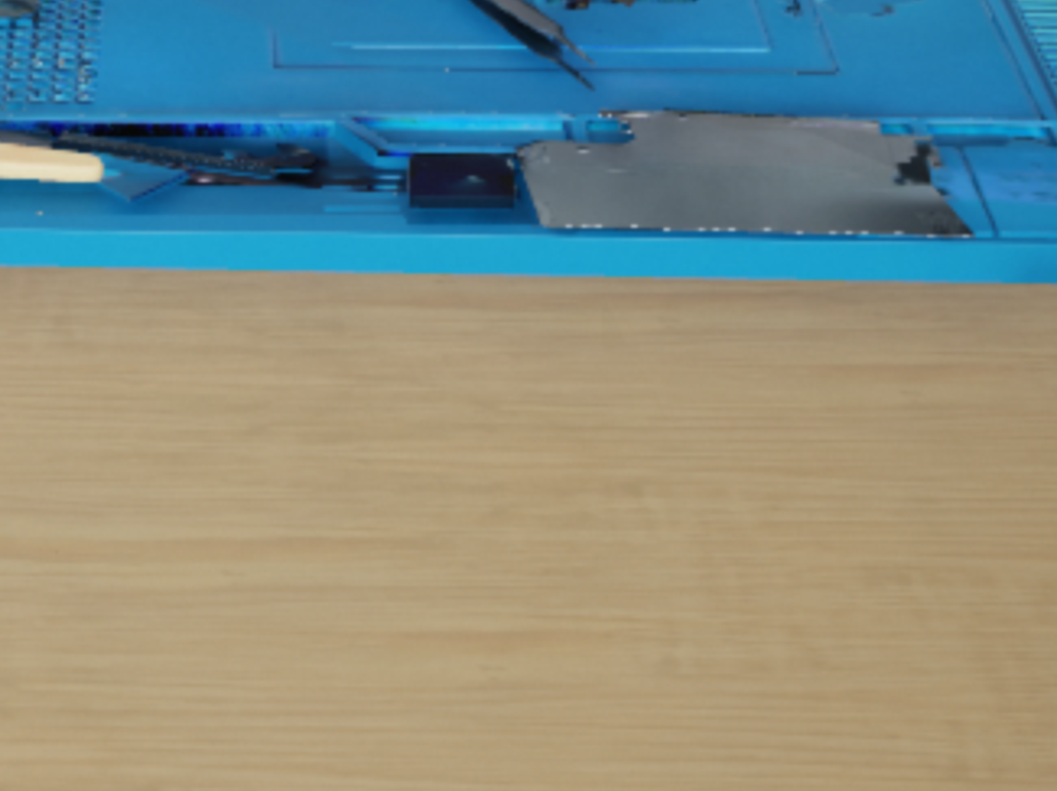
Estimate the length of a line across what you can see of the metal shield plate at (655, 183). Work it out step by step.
Actual span ~ 12.5 cm
Edges: (520, 167), (929, 174)
Span in pixels = sqrt((929 - 520)**2 + (174 - 167)**2) = 409 px
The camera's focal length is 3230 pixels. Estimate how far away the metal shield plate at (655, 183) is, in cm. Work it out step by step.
Distance = focal length * actual span / span in pixels = 3230 * 12.5 / 409 = 98.7 cm
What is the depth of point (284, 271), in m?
0.976
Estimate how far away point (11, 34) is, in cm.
111.3
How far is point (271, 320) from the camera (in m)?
0.951
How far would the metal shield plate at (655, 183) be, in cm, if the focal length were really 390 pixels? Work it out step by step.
Distance = focal length * actual span / span in pixels = 390 * 12.5 / 409 = 11.9 cm
